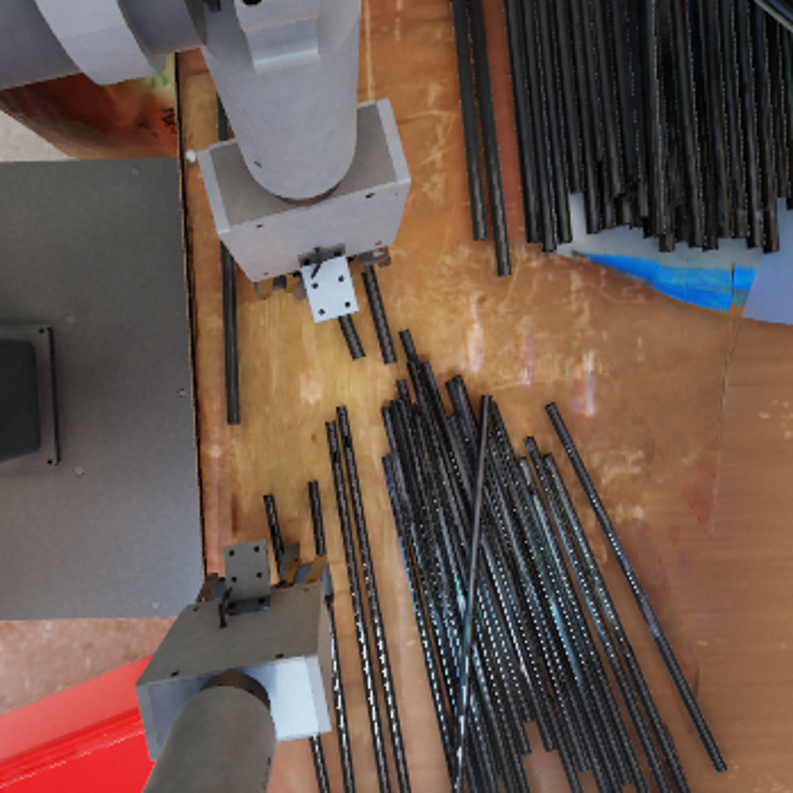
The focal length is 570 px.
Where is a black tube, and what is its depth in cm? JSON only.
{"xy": [671, 121], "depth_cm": 45.0}
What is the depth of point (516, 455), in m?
0.49
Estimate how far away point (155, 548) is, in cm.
72.1
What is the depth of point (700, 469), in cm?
49.0
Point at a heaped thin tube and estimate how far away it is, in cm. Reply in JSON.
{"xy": [407, 564], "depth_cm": 48.8}
